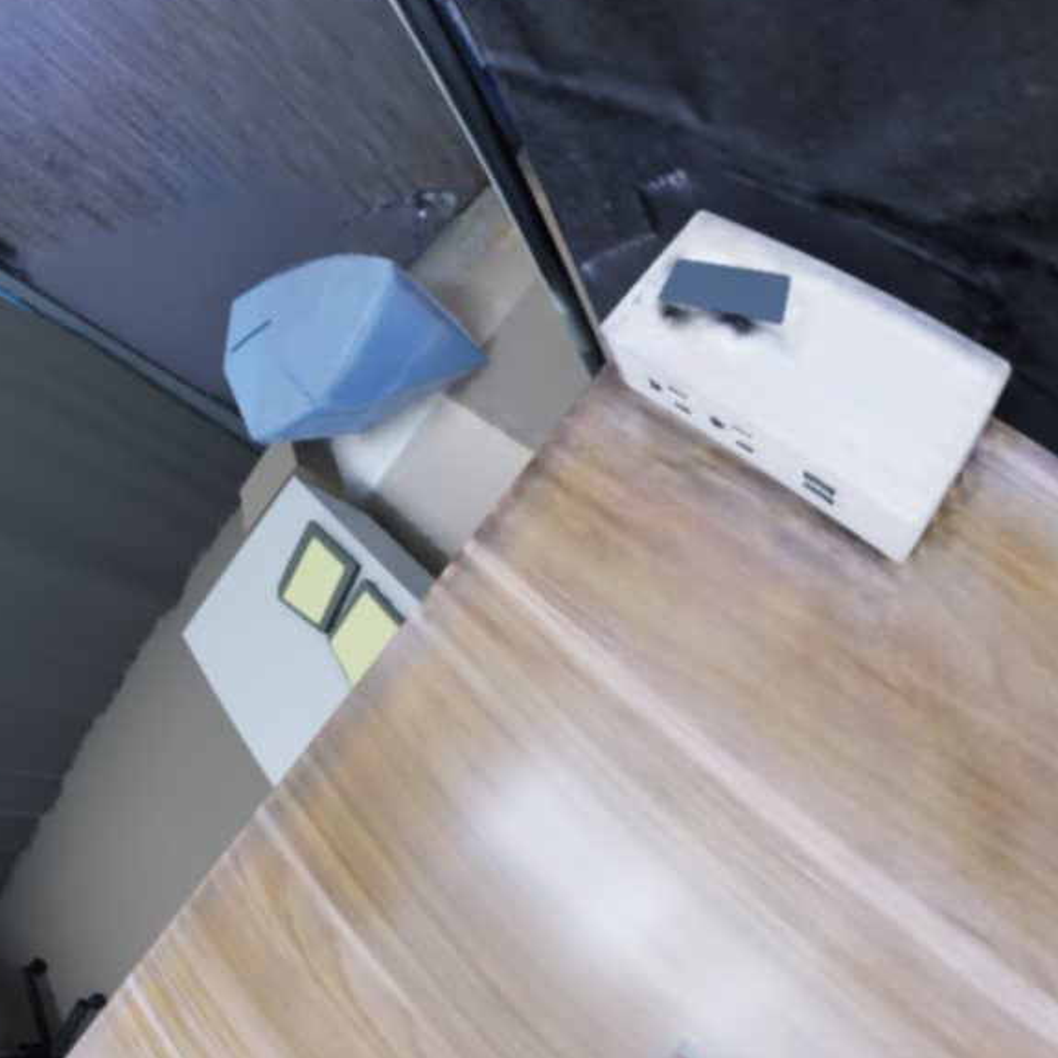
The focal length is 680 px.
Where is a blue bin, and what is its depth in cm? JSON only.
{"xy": [335, 368], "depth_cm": 106.5}
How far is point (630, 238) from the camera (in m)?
0.409
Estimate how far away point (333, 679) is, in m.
1.048
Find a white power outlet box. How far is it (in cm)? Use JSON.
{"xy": [906, 422], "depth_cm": 18.9}
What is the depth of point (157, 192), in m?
1.113
